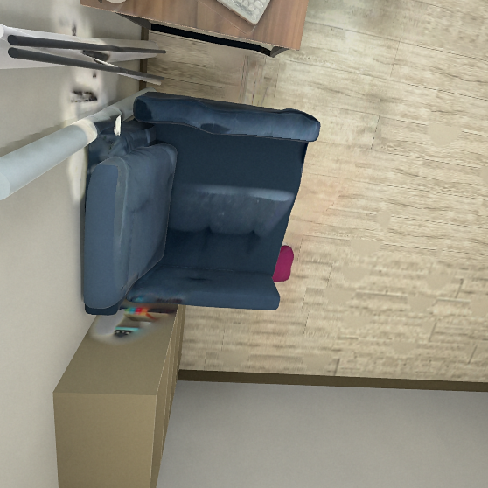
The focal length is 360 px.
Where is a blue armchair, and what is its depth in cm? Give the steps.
Pixel: (212, 212)
Edges: (191, 305), (207, 98)
Apparent size = sqrt((207 - 191)**2 + (305 - 98)**2) = 208 px
Real size ~ 86.9 cm
Distance = focal length * real size / apparent size = 360 * 86.9 / 208 = 150.4 cm
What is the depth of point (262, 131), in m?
1.32
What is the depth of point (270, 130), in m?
1.32
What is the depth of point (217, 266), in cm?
175.0
